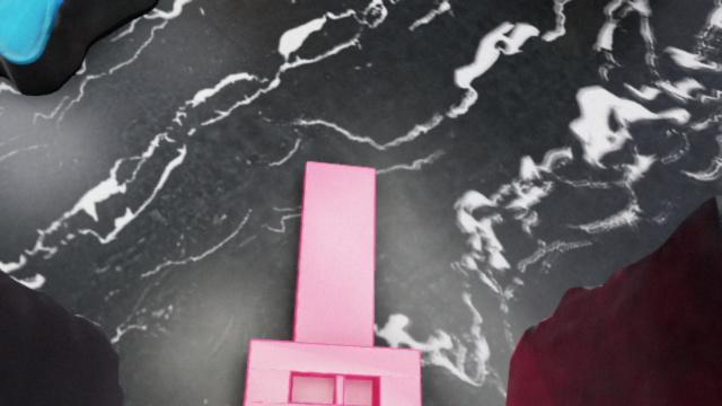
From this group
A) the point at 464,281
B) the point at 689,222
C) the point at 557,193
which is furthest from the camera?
the point at 557,193

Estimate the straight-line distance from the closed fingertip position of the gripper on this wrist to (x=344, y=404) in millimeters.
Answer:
109

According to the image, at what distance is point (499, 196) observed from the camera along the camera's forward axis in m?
0.24

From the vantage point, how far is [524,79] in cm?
26.5

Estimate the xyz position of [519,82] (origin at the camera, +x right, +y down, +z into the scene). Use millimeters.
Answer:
(67, -51, 264)

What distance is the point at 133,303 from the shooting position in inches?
7.69

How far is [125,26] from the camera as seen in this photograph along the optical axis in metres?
0.24

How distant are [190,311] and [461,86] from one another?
14.1 cm

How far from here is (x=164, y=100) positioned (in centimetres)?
23.0

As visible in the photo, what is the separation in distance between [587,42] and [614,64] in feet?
0.05

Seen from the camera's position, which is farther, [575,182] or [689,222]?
[575,182]

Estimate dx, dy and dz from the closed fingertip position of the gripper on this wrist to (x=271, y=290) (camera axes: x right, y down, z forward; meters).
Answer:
(-0.023, 0.014, 0.120)

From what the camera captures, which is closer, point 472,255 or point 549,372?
point 549,372

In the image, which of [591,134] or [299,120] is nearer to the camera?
[299,120]

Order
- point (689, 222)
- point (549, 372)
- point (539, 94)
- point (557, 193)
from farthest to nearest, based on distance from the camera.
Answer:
point (539, 94)
point (557, 193)
point (549, 372)
point (689, 222)

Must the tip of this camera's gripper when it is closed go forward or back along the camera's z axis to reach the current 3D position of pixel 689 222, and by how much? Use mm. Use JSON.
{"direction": "back", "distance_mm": 40}

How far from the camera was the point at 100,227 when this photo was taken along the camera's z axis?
0.20m

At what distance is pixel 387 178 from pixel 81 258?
10.8cm

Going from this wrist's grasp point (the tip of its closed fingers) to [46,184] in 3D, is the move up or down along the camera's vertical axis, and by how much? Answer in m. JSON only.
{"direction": "up", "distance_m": 0.021}

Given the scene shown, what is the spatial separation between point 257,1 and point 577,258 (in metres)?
0.16

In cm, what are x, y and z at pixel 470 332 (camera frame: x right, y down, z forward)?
(3.7, 4.4, 21.0)

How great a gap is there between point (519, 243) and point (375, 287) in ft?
0.19

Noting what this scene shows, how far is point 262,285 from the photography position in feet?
0.67

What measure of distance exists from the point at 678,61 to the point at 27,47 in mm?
270

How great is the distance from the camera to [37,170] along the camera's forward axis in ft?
0.69

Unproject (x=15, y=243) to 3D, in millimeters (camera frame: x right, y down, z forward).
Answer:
(-110, 13, 198)

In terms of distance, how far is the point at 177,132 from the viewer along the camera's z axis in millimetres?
225
